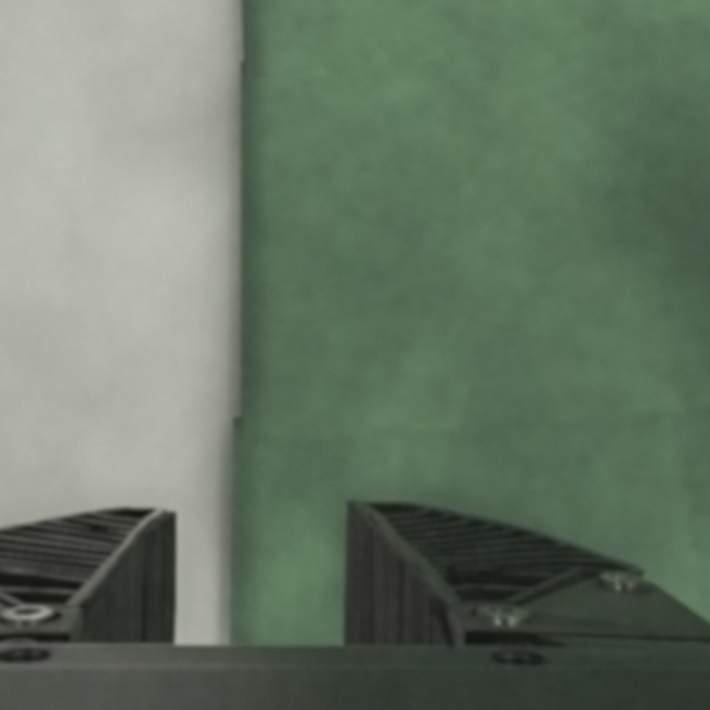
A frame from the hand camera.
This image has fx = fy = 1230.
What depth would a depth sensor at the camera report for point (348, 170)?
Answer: 228 mm
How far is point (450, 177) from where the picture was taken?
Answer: 224 mm
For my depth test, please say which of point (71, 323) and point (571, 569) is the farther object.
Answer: point (71, 323)
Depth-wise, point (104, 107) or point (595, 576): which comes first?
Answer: point (595, 576)
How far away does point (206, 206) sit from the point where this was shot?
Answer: 235 mm
